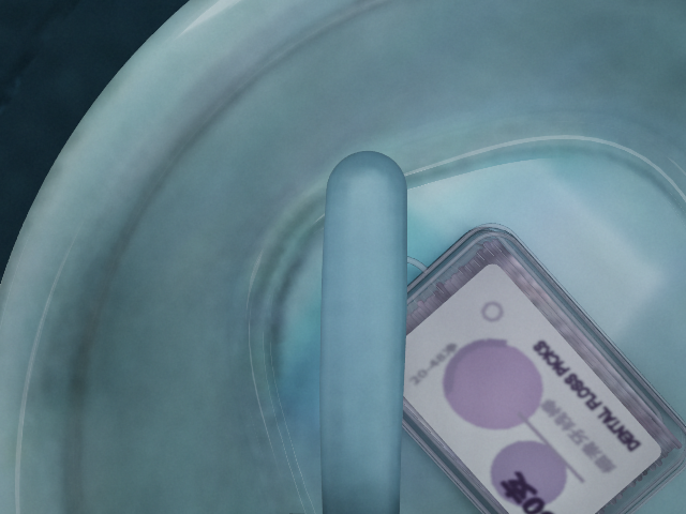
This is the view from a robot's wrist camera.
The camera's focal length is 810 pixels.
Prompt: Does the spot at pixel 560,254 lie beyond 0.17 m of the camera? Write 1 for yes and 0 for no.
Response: 1

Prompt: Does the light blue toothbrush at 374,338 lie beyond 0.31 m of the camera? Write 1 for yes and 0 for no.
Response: 0

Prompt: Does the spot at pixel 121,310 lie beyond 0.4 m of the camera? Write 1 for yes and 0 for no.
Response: 0

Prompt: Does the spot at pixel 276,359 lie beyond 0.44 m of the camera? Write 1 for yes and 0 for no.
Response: 0

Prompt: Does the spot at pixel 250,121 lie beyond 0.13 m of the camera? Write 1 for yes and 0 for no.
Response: 1

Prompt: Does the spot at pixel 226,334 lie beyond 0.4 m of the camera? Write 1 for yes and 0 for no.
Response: 0

